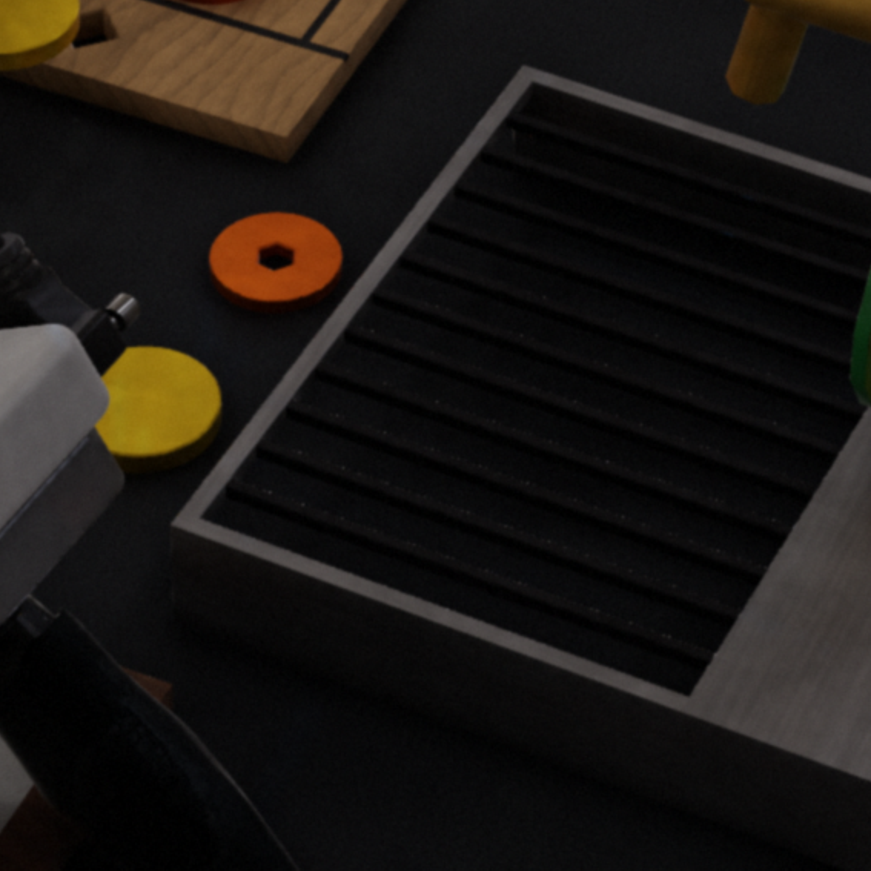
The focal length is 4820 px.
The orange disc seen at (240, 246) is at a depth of 95 cm.
